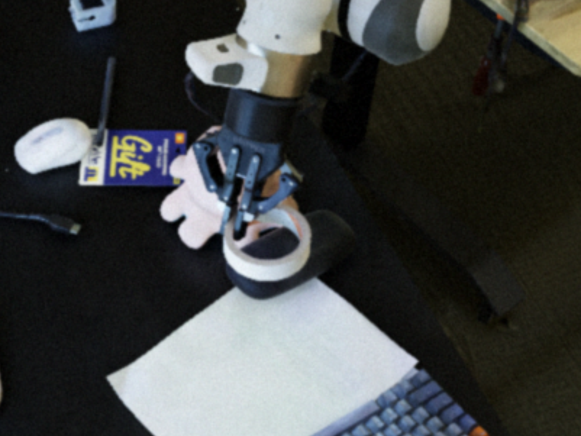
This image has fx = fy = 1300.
In this image, the depth of the white tape roll at (247,264) is roughly 138cm.
From the look of it, the black cable at (61,225) is 157cm from the camera.
The spot at pixel (325,191) lies at roughly 165cm from the camera.
The range from the camera to the spot at pixel (315,218) is 157cm.
The range from the camera to the spot at pixel (478,409) is 148cm.
The camera's distance to the spot at pixel (186,288) comes out to 155cm.
